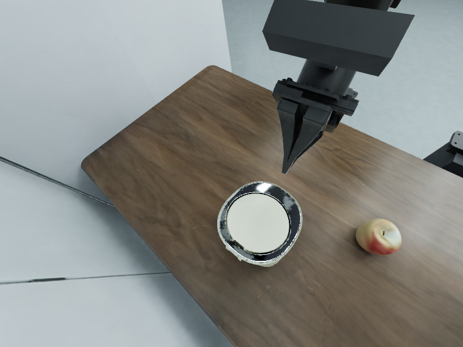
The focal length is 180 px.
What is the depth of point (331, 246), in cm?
39.1
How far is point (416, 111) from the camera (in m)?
1.475
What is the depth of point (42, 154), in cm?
48.3
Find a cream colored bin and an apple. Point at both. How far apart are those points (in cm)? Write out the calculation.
Cream colored bin: pixel (270, 209), depth ≈ 30.6 cm
Apple: pixel (373, 234), depth ≈ 33.8 cm
Offset in the image plane ≈ 20.3 cm
Depth offset = 33.8 - 30.6 = 3.2 cm
Total distance = √(offset in the image plane² + depth offset²) = √(20.3² + 3.2²) = 20.6 cm
